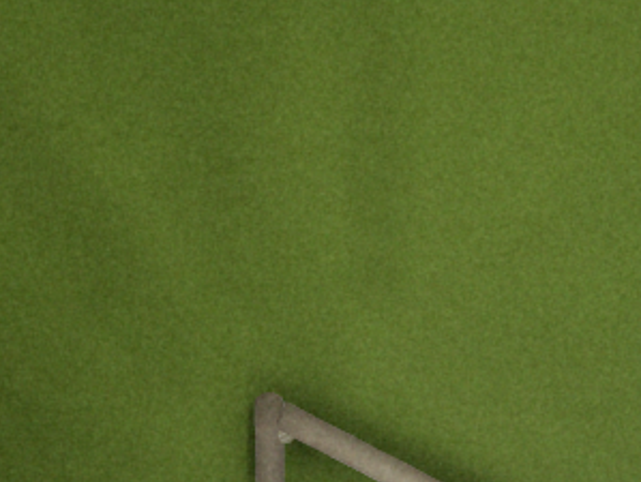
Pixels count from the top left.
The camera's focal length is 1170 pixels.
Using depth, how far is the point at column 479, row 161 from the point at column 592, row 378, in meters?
0.045 meters
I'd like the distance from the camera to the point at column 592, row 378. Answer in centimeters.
18.7 centimeters
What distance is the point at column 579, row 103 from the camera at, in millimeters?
160 millimeters
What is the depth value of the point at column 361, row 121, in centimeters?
16.1 centimeters
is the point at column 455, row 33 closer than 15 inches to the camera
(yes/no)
yes
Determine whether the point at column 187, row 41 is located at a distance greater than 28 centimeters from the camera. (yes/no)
no
